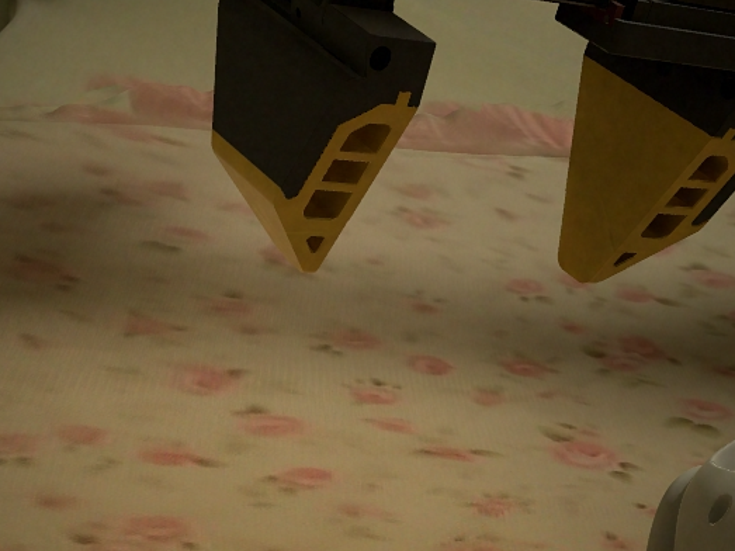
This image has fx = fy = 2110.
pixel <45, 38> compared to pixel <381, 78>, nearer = pixel <381, 78>
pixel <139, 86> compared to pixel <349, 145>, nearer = pixel <349, 145>
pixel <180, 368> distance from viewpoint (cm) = 87.6
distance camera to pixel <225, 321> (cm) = 91.9
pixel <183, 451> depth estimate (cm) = 81.0
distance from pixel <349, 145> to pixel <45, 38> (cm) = 79.5
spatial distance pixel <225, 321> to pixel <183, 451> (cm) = 11.9
